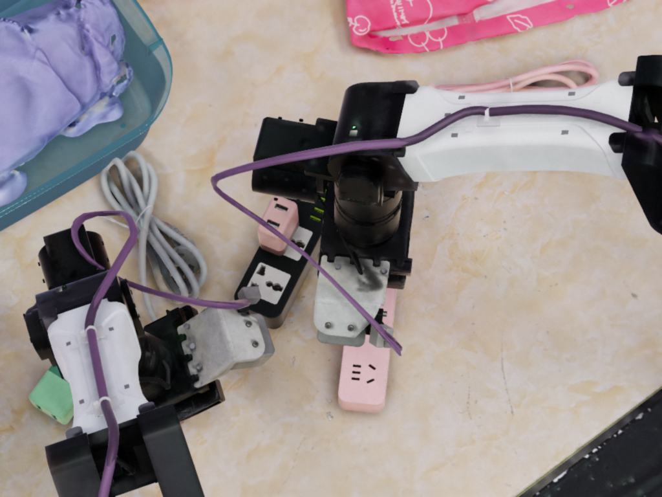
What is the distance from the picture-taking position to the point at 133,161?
162.5 centimetres

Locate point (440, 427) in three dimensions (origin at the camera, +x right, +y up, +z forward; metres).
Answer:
(0.103, -0.168, 1.508)

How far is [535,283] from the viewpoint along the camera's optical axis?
1.563 meters

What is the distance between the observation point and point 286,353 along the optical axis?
5.053ft

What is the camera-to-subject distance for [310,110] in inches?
64.71

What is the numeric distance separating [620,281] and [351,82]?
1.130ft

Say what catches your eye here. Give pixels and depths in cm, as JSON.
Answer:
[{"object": "bundled grey cable", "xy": [178, 261], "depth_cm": 153.5}]

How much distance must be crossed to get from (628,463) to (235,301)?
41.4 centimetres

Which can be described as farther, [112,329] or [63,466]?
[112,329]

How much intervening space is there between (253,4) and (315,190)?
43.5 cm

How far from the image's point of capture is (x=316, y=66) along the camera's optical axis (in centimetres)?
166.3

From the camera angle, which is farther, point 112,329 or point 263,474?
point 263,474

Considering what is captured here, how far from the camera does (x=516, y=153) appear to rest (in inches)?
46.90

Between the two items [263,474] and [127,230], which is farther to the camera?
[127,230]

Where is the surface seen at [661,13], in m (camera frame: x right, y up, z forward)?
(0.347, 0.246, 1.680)

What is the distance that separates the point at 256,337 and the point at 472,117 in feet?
1.018

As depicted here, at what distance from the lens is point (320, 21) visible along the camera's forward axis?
1.685 meters

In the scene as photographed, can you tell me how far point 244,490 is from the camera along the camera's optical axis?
1488mm
